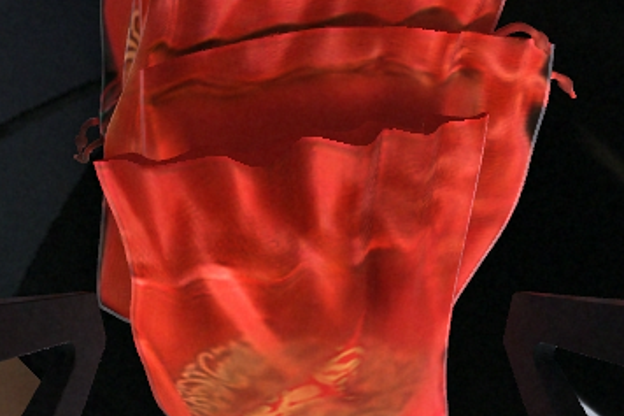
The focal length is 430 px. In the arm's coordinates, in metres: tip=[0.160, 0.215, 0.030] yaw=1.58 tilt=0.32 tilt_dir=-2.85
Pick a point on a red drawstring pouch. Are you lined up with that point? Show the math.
Red drawstring pouch: at (269, 276)
Spot straight below the gripper: (310, 310)
Gap right in the image ≈ -0.009 m
Gap up in the image ≈ 0.011 m
Image right, in the arm's axes = (cos(yaw), sin(yaw)) = (cos(1.58), sin(1.58)) = (-0.009, 1.000)
Image up, in the arm's axes = (-sin(yaw), cos(yaw)) = (-1.000, -0.009)
Move = gap right × image right + gap up × image up = -0.009 × (-0.009, 1.000) + 0.011 × (-1.000, -0.009) = (-0.011, -0.009) m
Goal = tip + move = (0.160, 0.215) + (-0.011, -0.009) = (0.149, 0.206) m
Length of the move = √((-0.011)² + (-0.009)²) = 0.014 m
Lined up (within 0.02 m)? 0.014 < 0.02, so yes
